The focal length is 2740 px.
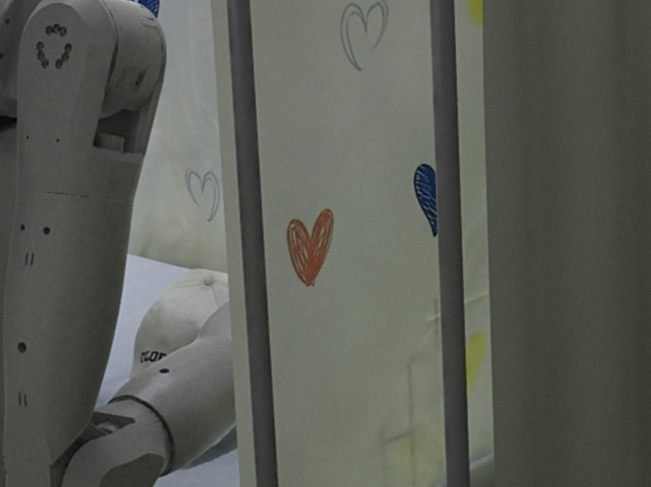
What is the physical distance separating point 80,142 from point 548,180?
0.443 m

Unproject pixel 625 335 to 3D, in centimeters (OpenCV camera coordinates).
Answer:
(29.5, 9.0, 269.3)

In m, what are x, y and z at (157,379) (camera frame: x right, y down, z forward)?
(-0.171, 0.138, 2.774)

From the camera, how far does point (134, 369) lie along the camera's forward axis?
322.6cm

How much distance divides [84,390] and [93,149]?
9.12 inches

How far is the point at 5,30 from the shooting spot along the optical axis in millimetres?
2655

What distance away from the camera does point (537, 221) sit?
253.9 centimetres

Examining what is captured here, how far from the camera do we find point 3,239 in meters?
2.783

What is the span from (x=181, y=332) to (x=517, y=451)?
700 millimetres

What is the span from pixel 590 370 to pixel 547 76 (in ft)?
1.026

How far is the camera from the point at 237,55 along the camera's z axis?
101.26 inches

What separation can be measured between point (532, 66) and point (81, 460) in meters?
0.582

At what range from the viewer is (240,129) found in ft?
8.520

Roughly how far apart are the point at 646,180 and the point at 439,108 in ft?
1.121

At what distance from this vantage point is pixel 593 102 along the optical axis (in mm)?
2574

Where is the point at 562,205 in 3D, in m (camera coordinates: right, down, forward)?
(0.223, -0.036, 2.582)

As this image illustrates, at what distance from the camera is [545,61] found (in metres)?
2.517

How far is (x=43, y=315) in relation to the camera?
259.9cm
